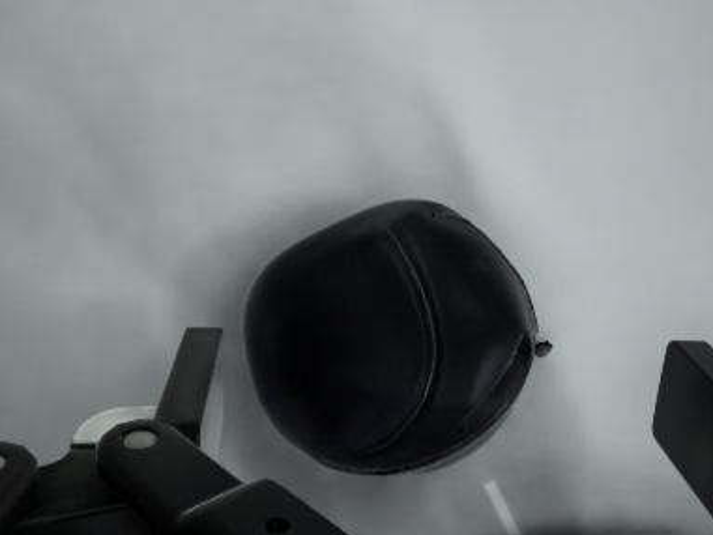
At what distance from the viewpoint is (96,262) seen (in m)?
0.181

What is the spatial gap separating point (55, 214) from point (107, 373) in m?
0.040

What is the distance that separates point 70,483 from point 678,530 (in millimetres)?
172

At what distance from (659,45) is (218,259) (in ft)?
0.349

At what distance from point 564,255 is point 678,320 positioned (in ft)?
0.112

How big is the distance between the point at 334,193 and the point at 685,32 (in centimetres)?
8.2

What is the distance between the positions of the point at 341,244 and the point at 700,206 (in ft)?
0.299

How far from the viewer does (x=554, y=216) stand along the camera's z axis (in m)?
0.187

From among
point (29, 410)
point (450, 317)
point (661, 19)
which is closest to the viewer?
point (450, 317)

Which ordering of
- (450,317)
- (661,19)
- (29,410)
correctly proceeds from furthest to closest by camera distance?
(29,410) → (661,19) → (450,317)

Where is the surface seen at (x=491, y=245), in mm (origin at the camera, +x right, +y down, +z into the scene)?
(26, -4, 159)

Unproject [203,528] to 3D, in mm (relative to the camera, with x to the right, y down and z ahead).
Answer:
(-17, 29, 90)

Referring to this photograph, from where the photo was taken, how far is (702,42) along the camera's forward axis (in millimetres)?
175

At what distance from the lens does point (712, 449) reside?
143mm

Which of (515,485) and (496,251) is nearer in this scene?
(496,251)

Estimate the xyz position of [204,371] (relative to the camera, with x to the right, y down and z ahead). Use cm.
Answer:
(-2.5, 1.7, 13.6)

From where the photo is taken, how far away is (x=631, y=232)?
0.190m

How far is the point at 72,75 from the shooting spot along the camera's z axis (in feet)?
0.546

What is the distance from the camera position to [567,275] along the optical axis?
7.57 inches

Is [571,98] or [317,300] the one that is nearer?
[317,300]

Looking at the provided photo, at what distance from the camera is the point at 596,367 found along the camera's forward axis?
202 millimetres

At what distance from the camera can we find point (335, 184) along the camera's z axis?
0.180 metres
